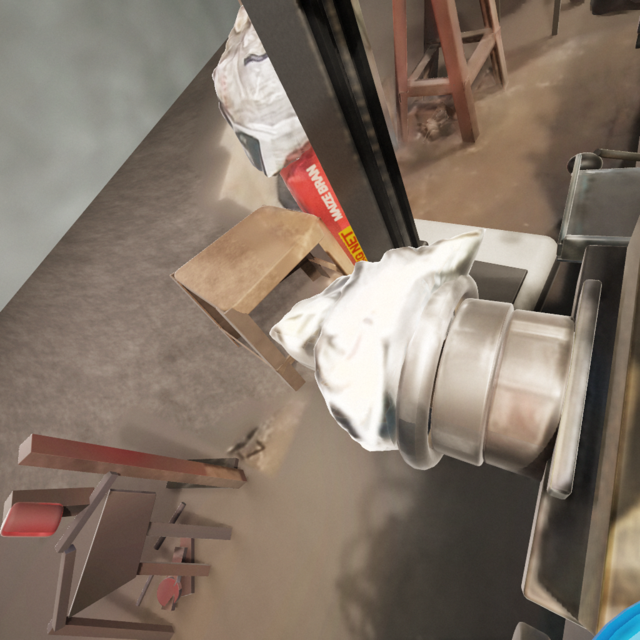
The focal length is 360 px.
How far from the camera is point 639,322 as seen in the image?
6.66 inches

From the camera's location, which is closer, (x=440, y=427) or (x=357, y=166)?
(x=440, y=427)

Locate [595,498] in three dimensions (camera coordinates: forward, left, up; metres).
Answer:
(0.173, -0.132, -0.085)

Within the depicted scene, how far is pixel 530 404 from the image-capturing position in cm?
19.5

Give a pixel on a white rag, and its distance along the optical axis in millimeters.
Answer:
(359, 362), 220 millimeters

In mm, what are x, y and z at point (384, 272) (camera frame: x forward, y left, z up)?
(235, -42, 30)

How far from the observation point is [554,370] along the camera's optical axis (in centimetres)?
19.3

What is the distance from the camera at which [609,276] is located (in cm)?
23.1

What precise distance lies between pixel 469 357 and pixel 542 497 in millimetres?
80

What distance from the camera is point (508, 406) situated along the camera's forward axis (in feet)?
0.66

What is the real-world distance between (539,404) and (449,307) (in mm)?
70

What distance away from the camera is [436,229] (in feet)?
3.59

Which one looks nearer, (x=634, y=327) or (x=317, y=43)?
(x=634, y=327)

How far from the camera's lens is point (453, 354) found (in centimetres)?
21.6

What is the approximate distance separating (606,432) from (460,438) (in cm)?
7.0

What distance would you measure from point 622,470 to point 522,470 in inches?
2.97

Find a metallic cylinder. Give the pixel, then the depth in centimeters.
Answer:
(489, 352), 20.8 centimeters

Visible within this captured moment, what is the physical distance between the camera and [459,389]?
0.21m

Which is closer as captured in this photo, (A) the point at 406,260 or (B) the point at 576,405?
(B) the point at 576,405
